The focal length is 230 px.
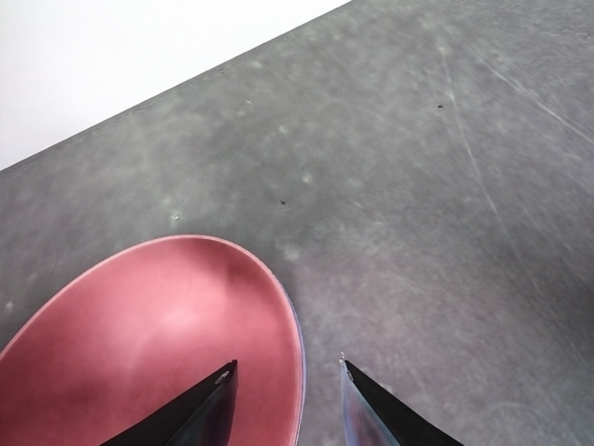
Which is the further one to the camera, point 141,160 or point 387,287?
point 141,160

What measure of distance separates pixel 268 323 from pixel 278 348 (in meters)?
0.02

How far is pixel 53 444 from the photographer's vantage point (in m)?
0.12

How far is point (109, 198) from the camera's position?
271 mm

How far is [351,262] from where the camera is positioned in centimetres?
20.4

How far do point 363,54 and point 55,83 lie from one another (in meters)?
0.41

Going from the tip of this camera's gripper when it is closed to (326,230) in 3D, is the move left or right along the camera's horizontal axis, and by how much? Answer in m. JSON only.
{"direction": "right", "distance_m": 0.031}

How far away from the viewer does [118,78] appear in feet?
1.03

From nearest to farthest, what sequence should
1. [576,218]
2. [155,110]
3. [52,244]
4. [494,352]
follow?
[494,352], [576,218], [52,244], [155,110]

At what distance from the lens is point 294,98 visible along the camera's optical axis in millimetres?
307

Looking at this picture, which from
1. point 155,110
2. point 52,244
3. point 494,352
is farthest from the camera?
point 155,110

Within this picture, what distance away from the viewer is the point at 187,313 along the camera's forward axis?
0.565 ft

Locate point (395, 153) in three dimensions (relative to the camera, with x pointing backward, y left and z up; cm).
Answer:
(-24.9, -10.8, 7.7)

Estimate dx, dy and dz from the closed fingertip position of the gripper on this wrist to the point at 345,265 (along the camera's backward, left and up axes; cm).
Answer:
(-12.2, -4.7, 1.7)

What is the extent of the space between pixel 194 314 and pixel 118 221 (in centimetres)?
16.5

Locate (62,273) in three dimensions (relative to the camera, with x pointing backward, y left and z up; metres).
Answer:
(-0.235, 0.244, -0.052)

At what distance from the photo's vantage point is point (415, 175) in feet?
0.77

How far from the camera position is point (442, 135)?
25.1cm

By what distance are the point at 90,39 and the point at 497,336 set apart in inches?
20.24

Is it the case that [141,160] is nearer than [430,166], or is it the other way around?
[430,166]

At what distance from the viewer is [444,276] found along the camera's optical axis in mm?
189

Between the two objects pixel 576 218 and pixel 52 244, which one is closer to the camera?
pixel 576 218

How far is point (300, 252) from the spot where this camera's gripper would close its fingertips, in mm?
135

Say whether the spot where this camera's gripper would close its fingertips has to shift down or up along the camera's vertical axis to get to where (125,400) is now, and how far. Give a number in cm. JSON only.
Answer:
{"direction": "down", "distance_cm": 5.8}

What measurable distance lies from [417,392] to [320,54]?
42.0 cm

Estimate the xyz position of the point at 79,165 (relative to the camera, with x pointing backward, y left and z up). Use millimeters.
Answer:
(-303, 292, 77)

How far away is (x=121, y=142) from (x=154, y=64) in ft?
0.40
